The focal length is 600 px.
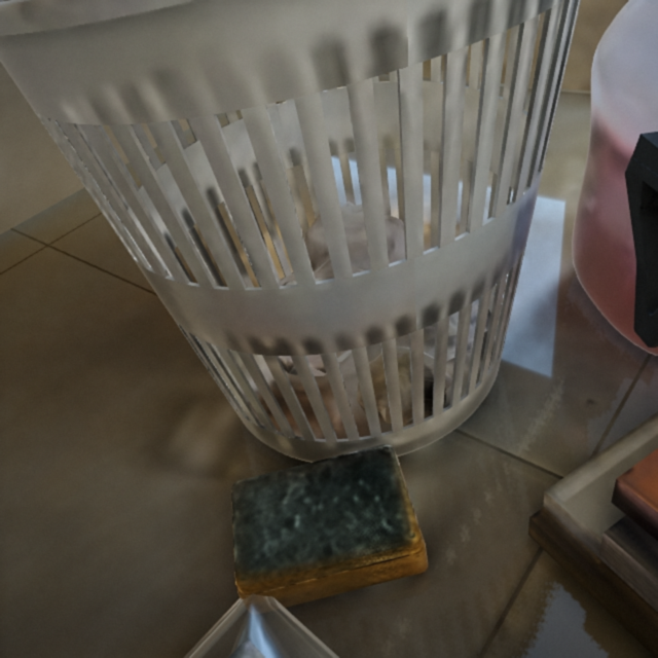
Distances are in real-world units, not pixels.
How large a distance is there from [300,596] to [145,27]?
0.887 feet

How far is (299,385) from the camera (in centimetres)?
43.8

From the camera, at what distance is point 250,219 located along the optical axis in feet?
0.747

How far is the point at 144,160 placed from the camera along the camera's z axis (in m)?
0.218

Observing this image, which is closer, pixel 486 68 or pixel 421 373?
pixel 486 68

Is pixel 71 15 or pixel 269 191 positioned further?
pixel 269 191

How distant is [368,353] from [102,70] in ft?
0.969

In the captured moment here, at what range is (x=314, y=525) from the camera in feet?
1.049

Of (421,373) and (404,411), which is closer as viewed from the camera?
(421,373)

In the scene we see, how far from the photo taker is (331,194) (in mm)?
219

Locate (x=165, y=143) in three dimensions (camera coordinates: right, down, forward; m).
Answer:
(-0.057, -0.064, 0.208)

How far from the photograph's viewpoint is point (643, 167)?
0.246 meters

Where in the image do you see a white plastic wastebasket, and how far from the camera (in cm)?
(183,66), 18.3 cm

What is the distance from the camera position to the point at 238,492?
1.130ft

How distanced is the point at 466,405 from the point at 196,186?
22.3 centimetres

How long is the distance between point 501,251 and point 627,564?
15.0 cm

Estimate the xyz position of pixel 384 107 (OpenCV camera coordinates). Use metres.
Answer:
(0.040, -0.160, 0.432)

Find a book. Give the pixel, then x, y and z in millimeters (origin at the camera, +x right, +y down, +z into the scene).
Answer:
[626,556], at (129, 99, 259)

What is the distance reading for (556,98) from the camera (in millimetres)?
265
